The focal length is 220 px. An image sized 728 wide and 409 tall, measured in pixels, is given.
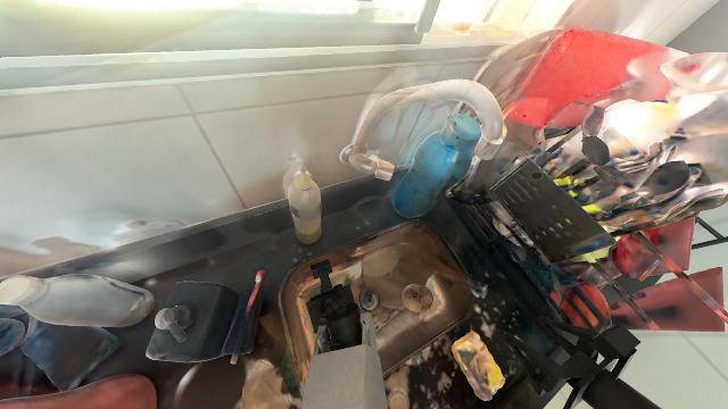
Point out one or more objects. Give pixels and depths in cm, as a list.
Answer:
- white tap (494, 126): 24.5 cm
- black soap dispenser (222, 302): 36.0 cm
- black dish rack (521, 195): 42.9 cm
- cutlery (679, 139): 27.2 cm
- white plastic bottle (60, 302): 28.4 cm

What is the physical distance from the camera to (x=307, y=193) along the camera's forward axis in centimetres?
37.1

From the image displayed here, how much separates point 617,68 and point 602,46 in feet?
0.171

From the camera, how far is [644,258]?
0.462 metres

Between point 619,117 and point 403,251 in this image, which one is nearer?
point 619,117

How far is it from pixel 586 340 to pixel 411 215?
0.401 metres

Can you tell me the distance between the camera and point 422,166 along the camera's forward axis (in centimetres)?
46.9

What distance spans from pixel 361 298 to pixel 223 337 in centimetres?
36.4

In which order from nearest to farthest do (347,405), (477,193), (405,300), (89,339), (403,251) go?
(347,405)
(89,339)
(477,193)
(405,300)
(403,251)

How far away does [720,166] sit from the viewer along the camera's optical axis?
253 mm

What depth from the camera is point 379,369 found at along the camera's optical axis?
320 mm

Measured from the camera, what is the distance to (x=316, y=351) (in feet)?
1.087

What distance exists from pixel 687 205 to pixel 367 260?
0.624m

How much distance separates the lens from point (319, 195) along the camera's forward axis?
0.395 metres

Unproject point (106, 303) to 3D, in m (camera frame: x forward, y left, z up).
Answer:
(0.335, 0.401, -0.155)

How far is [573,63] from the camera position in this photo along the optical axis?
1.284 feet

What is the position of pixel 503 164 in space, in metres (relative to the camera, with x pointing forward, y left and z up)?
(0.465, -0.301, 0.087)
